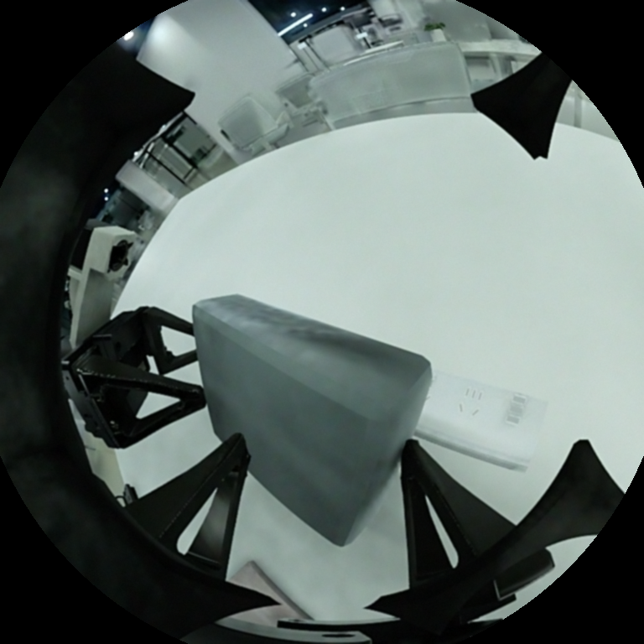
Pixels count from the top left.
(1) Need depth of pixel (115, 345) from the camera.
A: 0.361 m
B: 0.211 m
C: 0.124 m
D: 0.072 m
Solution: C
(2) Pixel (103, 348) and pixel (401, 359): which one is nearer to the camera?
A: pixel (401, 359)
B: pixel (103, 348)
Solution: A
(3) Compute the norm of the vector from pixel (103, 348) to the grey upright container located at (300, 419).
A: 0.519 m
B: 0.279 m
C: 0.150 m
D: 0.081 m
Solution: C
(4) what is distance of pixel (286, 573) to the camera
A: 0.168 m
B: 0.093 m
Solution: A
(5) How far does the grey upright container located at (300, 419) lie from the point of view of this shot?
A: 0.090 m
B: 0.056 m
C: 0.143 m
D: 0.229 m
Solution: A
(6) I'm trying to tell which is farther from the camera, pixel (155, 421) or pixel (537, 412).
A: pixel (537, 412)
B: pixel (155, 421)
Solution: A
